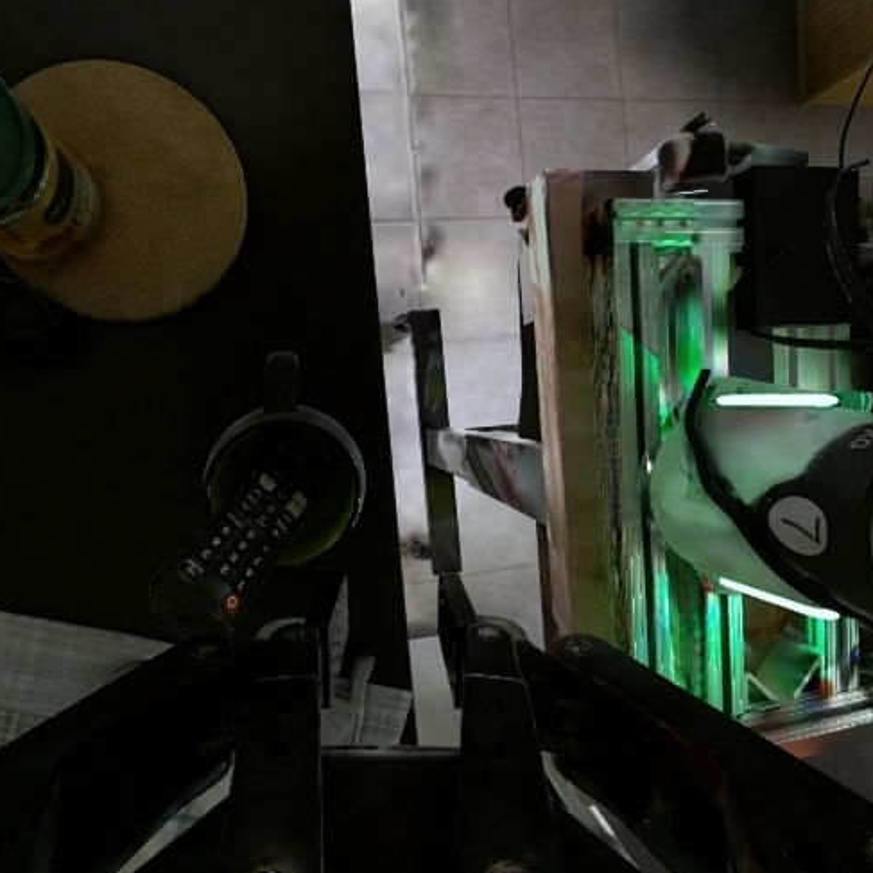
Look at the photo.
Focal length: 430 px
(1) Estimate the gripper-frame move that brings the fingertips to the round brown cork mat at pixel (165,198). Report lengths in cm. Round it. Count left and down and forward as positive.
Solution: [17, -22, 19]
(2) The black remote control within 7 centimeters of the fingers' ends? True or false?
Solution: false
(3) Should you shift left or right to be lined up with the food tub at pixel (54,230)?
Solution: left
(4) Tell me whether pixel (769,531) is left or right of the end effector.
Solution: right
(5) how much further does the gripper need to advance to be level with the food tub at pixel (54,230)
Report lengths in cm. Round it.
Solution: 15
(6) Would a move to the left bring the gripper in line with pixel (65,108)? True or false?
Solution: true
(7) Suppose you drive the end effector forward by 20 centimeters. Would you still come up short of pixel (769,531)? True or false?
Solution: false
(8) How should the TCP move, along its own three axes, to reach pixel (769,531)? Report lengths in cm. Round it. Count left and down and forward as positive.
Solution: [-24, 2, 13]
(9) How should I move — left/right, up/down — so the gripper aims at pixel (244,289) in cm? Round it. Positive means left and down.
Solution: [12, -15]
